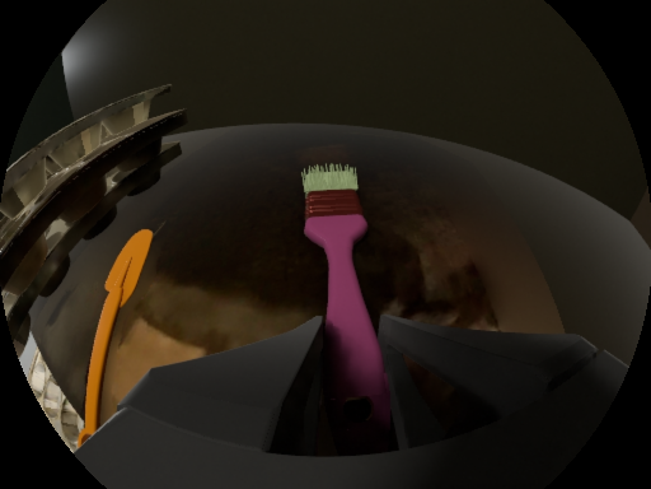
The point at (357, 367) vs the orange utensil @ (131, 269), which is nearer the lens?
The point at (357, 367).
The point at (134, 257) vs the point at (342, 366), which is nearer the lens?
The point at (342, 366).
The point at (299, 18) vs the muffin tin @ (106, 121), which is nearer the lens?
The muffin tin @ (106, 121).
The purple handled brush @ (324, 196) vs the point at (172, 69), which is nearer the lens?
The purple handled brush @ (324, 196).
